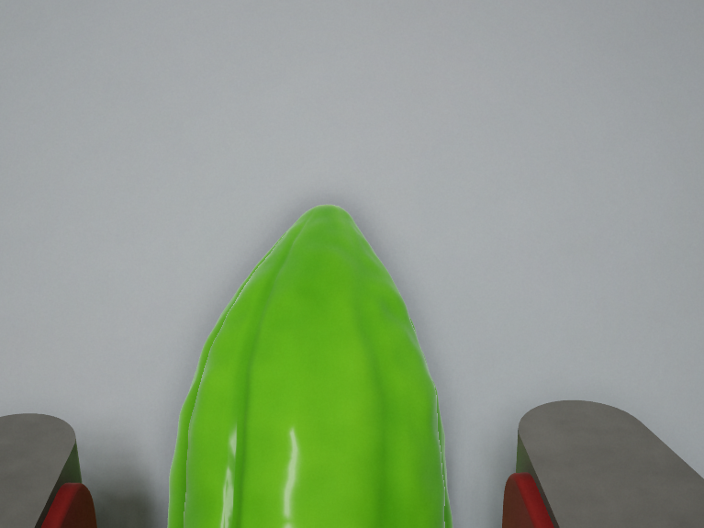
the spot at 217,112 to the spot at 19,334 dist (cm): 7
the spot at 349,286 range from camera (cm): 19
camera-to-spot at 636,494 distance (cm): 14
